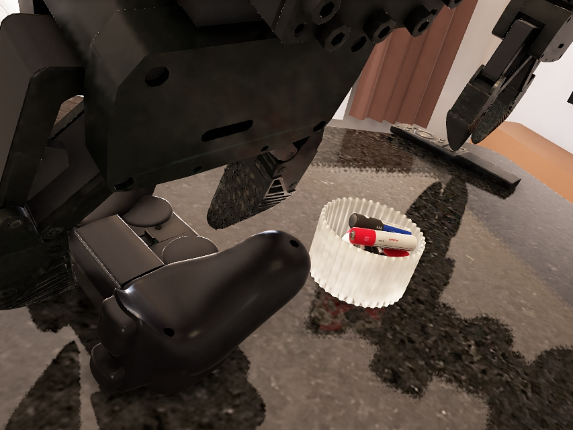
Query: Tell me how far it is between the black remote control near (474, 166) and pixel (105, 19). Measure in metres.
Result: 0.490
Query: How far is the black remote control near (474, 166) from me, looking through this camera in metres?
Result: 0.510
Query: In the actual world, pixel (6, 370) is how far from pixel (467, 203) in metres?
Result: 0.398
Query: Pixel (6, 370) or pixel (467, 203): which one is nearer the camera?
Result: pixel (6, 370)
